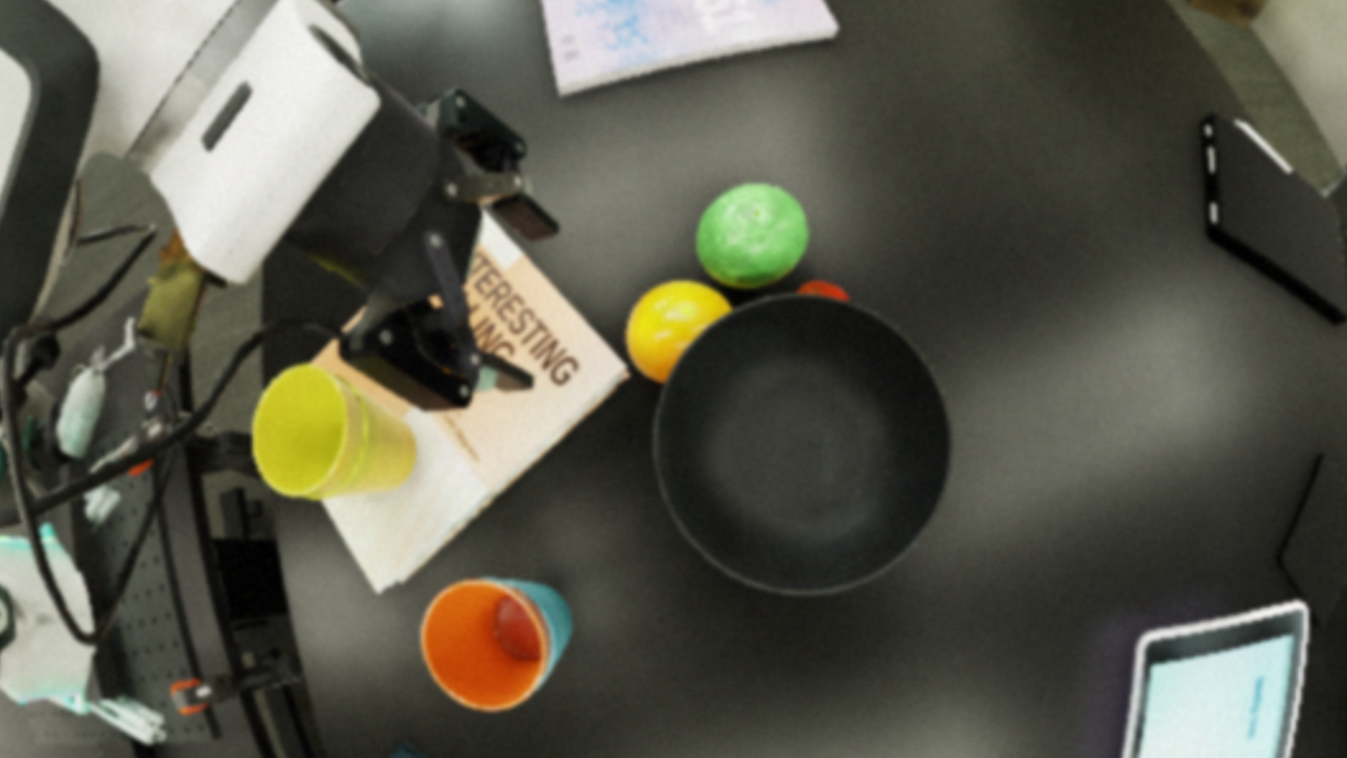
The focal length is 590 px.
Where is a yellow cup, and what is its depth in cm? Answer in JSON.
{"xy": [307, 437], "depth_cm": 34.5}
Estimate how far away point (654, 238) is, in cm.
46.1
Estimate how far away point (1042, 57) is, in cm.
47.0
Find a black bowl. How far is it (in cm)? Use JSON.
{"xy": [835, 432], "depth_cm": 37.5}
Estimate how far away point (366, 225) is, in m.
0.192
